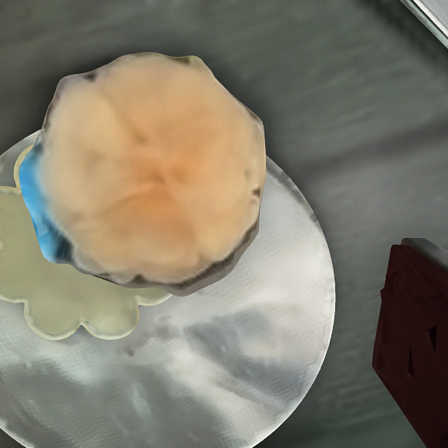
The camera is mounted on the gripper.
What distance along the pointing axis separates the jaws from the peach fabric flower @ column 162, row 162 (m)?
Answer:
Projected onto the approach axis, the distance from the fingertips to the peach fabric flower @ column 162, row 162 comes to 0.029 m.
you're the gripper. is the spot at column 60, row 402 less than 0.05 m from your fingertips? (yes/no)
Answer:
No.
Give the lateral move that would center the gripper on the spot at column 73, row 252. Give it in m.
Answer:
The TCP must translate sideways to align with the spot at column 73, row 252, by 0.019 m left.
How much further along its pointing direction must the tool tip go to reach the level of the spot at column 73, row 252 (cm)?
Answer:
Moving straight along its axis, the tool tip reaches the level of the spot at column 73, row 252 after 2.7 cm.
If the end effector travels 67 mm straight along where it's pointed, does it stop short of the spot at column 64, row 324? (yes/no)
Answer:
No.
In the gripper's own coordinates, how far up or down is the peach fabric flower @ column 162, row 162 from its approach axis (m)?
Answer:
The TCP, moving up or down in gripper coordinates to center on the peach fabric flower @ column 162, row 162, needs to go 0.017 m up.
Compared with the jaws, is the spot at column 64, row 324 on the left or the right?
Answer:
Measured against the claw, the spot at column 64, row 324 lies left.
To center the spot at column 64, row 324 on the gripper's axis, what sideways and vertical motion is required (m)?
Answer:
The sideways and vertical offset from the gripper's axis to the spot at column 64, row 324 is 0.025 m left and 0.024 m down.
